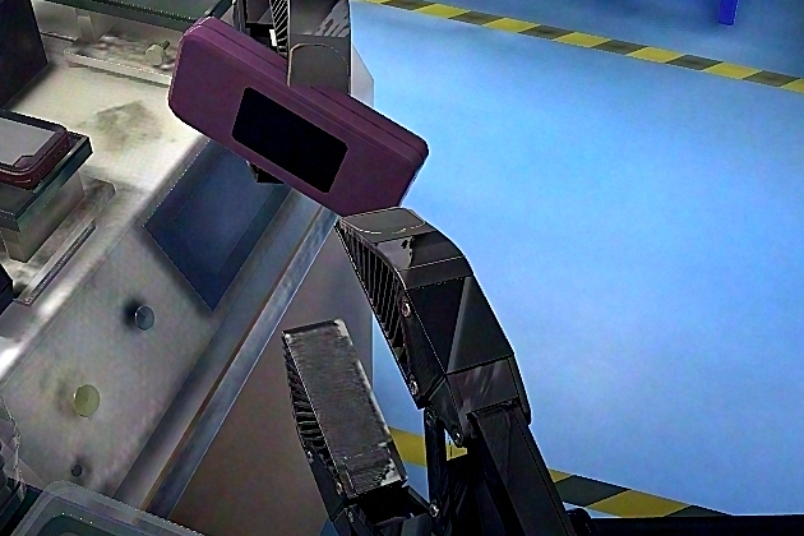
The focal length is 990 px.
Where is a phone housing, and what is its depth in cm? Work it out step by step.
Pixel: (226, 73)
Edge pixels: (176, 55), (408, 193)
Span in pixels = √((408 - 176)² + (193 - 55)²) = 270 px
Real span ≈ 10.9 cm
Depth = focal length · real span / span in pixels = 990 · 10.9 / 270 = 40.0 cm
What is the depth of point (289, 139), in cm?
40.4
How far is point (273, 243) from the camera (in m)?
0.863
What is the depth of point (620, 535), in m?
1.029
